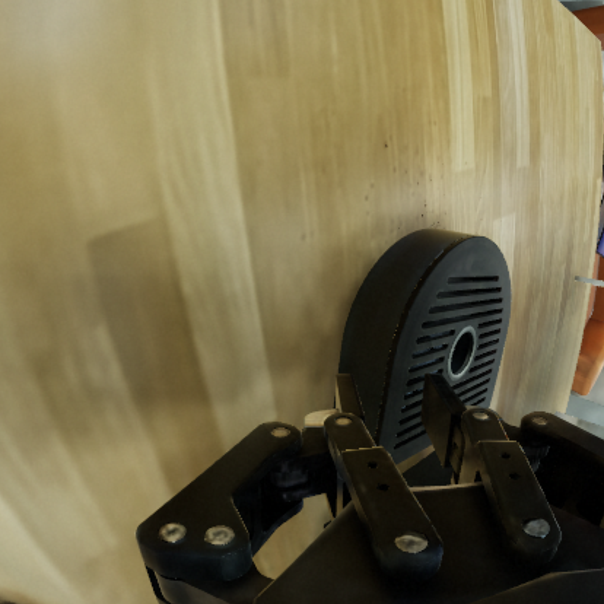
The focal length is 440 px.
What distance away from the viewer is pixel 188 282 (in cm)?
13.6

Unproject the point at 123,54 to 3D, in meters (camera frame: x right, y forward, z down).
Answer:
(-0.051, 0.103, -0.070)

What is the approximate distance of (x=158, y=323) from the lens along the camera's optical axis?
132mm

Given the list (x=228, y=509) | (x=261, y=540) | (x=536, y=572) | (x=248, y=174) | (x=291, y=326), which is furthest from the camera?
(x=291, y=326)

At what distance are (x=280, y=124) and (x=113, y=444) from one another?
122 mm

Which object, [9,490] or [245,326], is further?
[245,326]

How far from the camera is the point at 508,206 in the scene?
28.0cm

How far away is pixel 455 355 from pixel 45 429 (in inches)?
9.18

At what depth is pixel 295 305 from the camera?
0.17m

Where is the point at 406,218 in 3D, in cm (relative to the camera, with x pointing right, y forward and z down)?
(5.0, 20.3, -4.1)

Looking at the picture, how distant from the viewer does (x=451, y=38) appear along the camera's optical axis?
0.20 meters

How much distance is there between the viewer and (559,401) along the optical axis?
566 millimetres

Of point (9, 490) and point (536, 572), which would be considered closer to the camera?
point (536, 572)

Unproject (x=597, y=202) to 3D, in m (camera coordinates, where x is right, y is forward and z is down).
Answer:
(0.392, 0.481, -0.142)

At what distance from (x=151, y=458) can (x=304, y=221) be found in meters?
0.10

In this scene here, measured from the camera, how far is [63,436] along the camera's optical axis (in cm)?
11.6

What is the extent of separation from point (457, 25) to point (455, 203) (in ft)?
0.34

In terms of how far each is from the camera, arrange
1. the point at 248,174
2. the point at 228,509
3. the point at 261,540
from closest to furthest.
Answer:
1. the point at 228,509
2. the point at 261,540
3. the point at 248,174

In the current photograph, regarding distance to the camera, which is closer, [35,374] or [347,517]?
[347,517]

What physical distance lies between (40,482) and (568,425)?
166 millimetres

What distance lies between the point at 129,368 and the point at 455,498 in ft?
0.33

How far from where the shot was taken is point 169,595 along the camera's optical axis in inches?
2.95

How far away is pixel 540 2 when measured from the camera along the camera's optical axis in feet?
0.87
